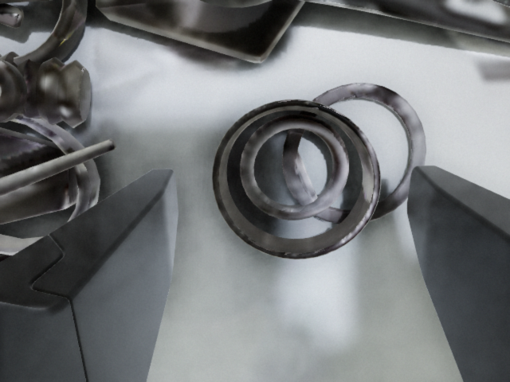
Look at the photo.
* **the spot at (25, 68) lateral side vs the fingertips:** left
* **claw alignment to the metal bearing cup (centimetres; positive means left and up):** (0, -1)
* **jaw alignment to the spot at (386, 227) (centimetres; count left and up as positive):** (-2, -2)
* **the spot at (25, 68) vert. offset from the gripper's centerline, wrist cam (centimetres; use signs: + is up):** 2
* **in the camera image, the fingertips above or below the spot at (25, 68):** below
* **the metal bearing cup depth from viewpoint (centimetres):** 13
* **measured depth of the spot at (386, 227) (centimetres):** 13
